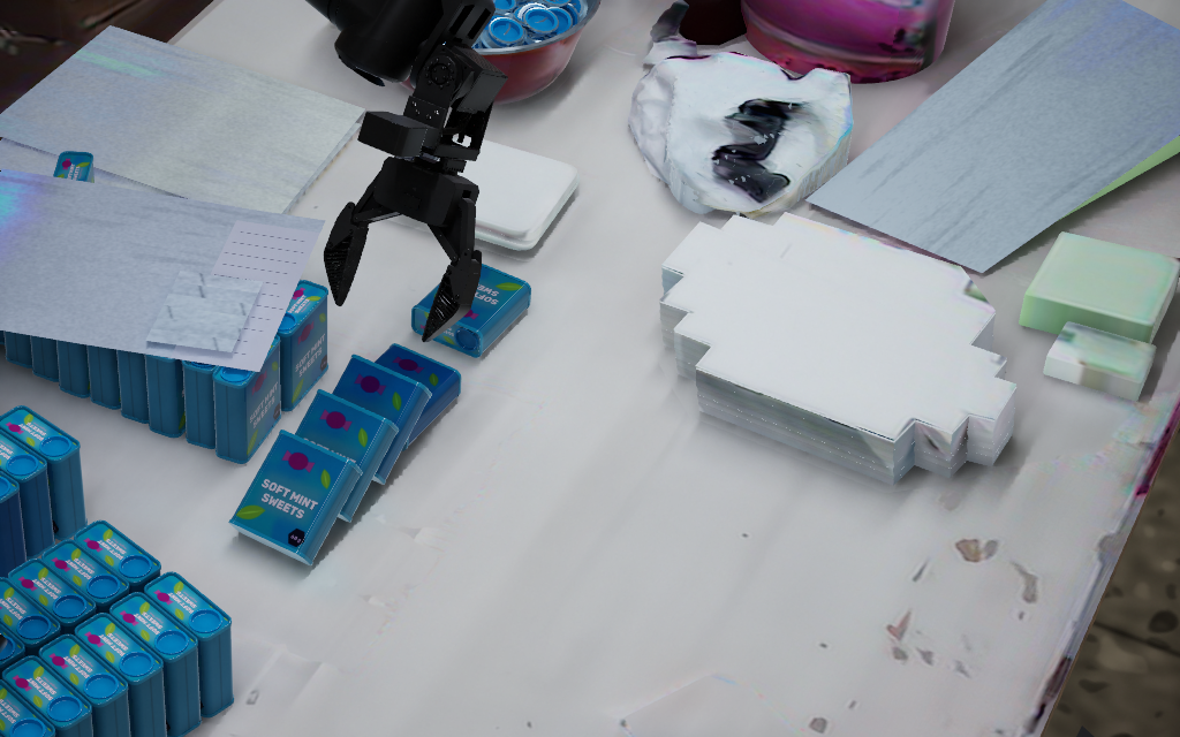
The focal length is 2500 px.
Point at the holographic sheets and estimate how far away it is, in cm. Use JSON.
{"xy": [150, 108], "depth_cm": 283.8}
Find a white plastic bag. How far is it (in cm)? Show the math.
Pixel: (793, 141)
Endpoints: (629, 124), (850, 144)
Apparent size = sqrt((850 - 629)^2 + (144 - 124)^2) = 222 px
Real size: about 25.4 cm
Depth = focal length * real size / apparent size = 2500 * 25.4 / 222 = 286.0 cm
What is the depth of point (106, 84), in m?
2.871
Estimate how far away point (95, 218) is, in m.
2.517
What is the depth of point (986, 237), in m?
2.736
